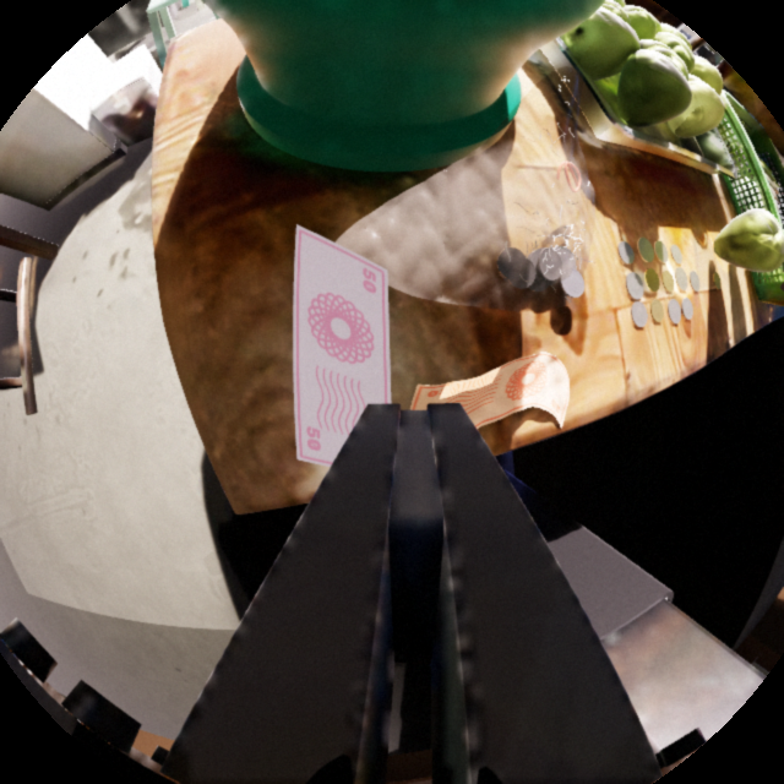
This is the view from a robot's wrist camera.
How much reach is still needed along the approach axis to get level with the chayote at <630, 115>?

roughly 0.203 m

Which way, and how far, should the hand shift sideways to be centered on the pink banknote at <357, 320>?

0.038 m left

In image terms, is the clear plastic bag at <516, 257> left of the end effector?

no

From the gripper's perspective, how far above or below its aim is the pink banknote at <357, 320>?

0.026 m up

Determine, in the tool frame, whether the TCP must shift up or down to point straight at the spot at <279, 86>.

up

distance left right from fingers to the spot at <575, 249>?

0.127 m right

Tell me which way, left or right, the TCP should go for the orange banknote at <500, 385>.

right

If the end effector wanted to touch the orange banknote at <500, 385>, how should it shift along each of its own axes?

0.063 m right, 0.018 m down, 0.161 m forward

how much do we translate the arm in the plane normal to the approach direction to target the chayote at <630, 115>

0.234 m right, 0.268 m up

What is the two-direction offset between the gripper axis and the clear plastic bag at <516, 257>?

0.073 m right, 0.073 m up

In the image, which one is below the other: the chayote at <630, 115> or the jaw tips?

the jaw tips

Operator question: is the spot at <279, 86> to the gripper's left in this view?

yes

